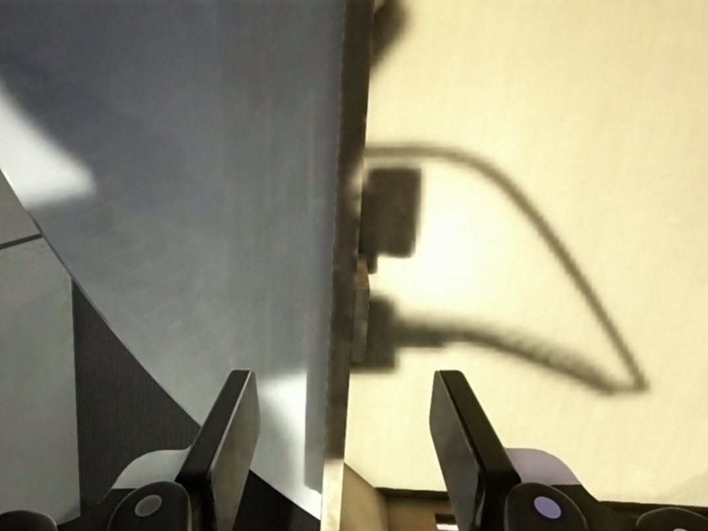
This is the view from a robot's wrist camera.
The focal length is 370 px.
Input: I'd like the distance from the camera to point [421, 185]. (Unit: m)
Output: 0.170 metres
Input: Is point [40, 372] or is point [630, 451] the farther one from the camera?
Output: point [40, 372]
Input: From this vantage point, how far off is point [157, 423]? (Unit: m)
Output: 1.105 metres
Input: Does point [62, 58] lie beyond 0.3 metres of the camera? (yes/no)
Output: no
Input: What is the distance between the camera and point [659, 99]? (Unit: m)
Output: 0.160 metres
Input: Tell me how far into the scene point [209, 466] sits, measured from the camera. (Unit: m)
Output: 0.070 metres
